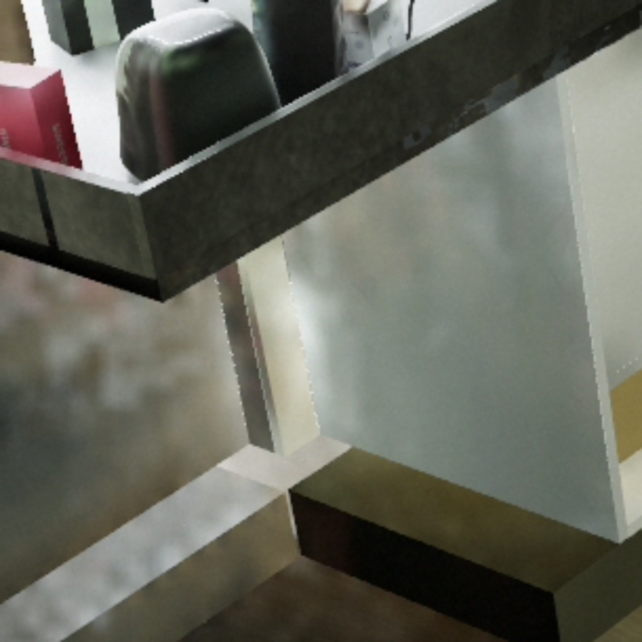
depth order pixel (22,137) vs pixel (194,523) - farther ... pixel (194,523)
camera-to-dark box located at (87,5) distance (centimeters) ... 365
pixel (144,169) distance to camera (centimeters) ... 322
